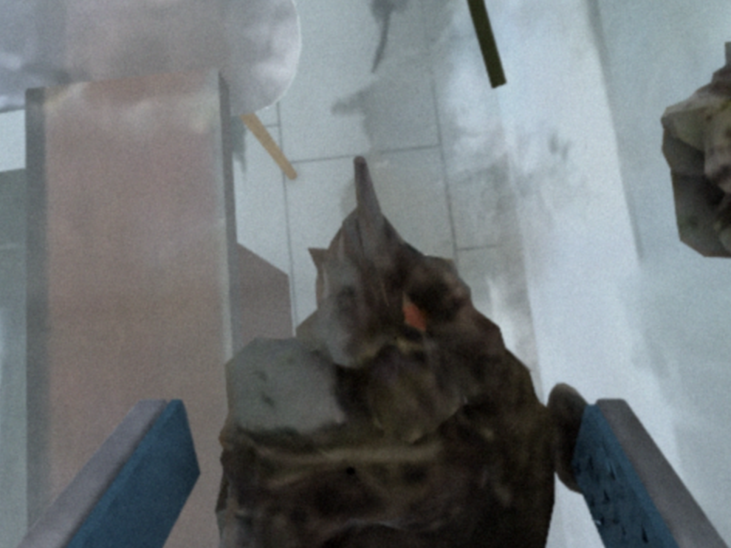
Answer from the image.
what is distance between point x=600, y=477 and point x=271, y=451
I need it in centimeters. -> 6.1
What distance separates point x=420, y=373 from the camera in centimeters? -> 8.0
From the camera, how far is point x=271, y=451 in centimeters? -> 8.7
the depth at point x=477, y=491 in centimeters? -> 7.7
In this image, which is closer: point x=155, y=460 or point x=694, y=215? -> point x=155, y=460
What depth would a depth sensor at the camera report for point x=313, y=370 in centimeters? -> 8.9
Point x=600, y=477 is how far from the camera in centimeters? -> 8.0
